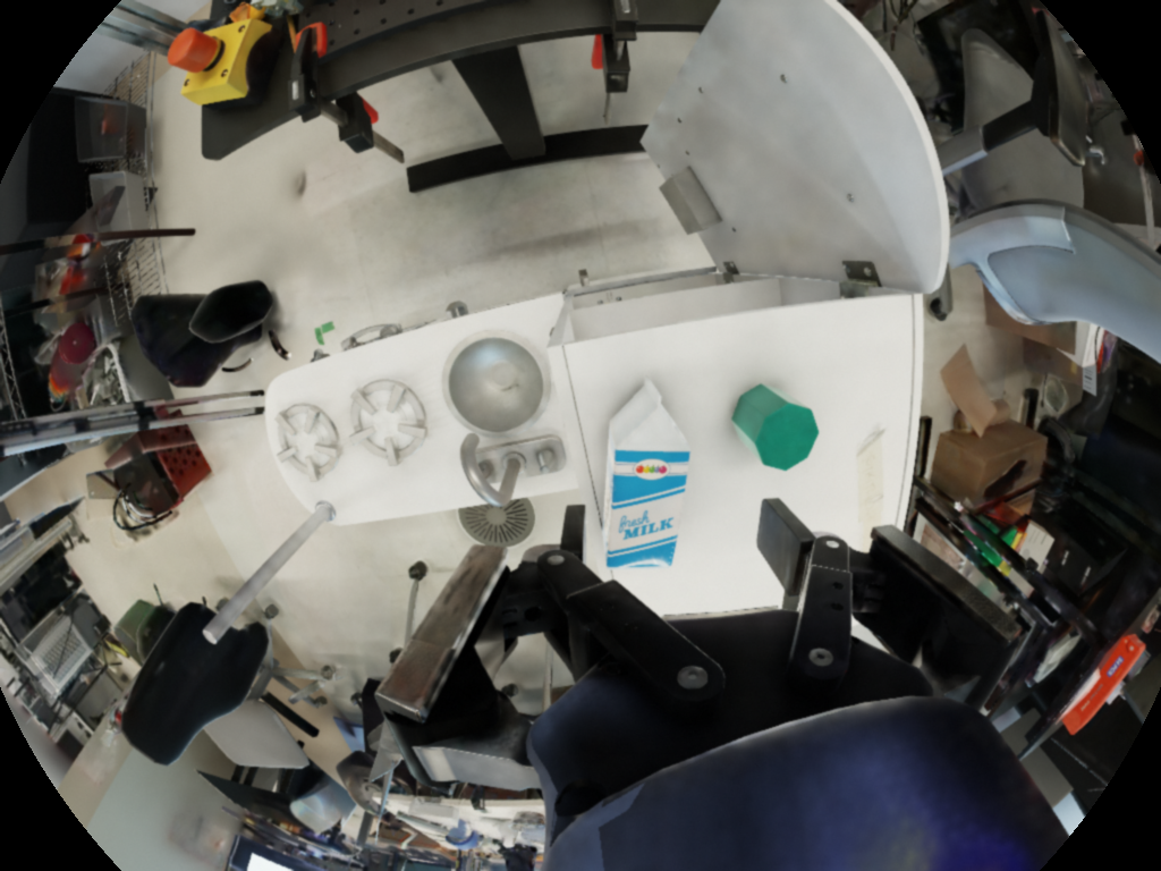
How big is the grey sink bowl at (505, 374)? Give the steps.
Physical size ≈ 16.4 cm
Edge pixels: (442, 383), (550, 383)
Size in the image = 550 - 442 = 108 px
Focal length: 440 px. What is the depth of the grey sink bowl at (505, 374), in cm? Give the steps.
Distance from the camera = focal length × physical size / size in the image = 440 × 16.4 / 108 = 66.8 cm
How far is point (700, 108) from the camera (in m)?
0.344
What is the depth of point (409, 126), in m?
0.836
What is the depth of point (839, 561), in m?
0.104
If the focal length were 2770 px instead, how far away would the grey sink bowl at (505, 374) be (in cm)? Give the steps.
Distance from the camera = focal length × physical size / size in the image = 2770 × 16.4 / 108 = 420.6 cm
